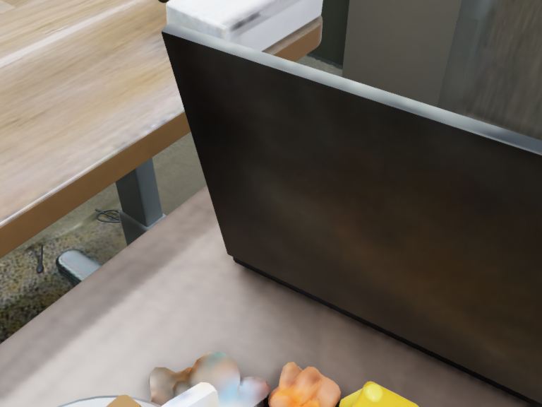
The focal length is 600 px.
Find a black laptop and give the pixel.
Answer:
(300, 179)

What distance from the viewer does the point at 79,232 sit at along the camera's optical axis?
1576mm

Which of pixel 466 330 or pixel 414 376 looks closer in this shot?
pixel 466 330

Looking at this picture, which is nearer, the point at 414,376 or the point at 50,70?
the point at 414,376

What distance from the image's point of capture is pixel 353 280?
38.6 cm

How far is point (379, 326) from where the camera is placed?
1.370ft

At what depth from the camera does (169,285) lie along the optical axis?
46.4 centimetres

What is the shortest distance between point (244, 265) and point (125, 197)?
61.2 cm

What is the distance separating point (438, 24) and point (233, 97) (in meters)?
1.611

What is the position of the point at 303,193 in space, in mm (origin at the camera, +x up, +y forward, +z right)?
(5, 339, 19)

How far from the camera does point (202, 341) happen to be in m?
0.427

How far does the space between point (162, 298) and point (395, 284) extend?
0.604 ft

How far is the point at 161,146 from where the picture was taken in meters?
0.478

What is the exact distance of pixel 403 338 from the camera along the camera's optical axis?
424mm

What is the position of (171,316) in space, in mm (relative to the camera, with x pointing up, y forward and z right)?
(-83, 443, -74)

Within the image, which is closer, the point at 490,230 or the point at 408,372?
the point at 490,230

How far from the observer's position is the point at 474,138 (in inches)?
9.39

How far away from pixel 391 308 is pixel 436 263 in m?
0.077
